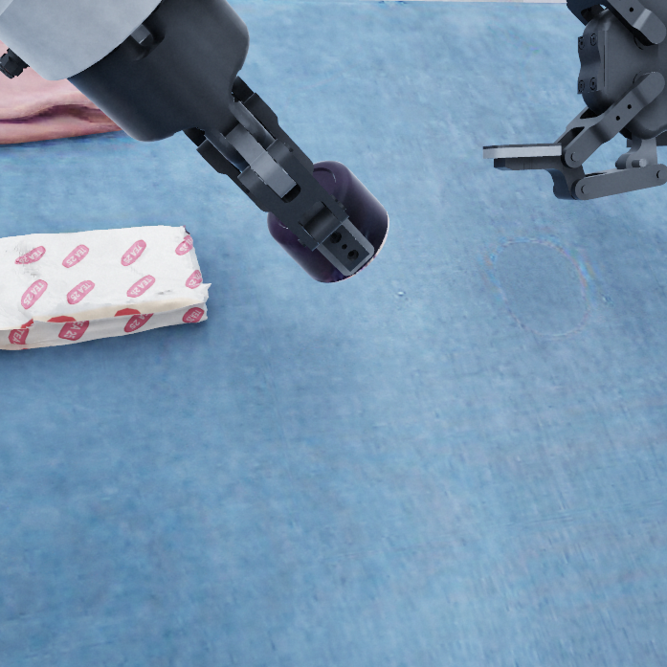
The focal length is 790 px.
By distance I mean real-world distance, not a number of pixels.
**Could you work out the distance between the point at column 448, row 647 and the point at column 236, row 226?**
~32.6 centimeters

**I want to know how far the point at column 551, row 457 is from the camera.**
~51.6 centimeters

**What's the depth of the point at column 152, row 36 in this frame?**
~31.9 centimeters

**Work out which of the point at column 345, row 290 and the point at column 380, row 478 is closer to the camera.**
the point at column 380, row 478

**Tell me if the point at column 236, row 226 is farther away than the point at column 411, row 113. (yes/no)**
no

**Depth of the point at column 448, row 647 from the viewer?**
~44.0 centimeters

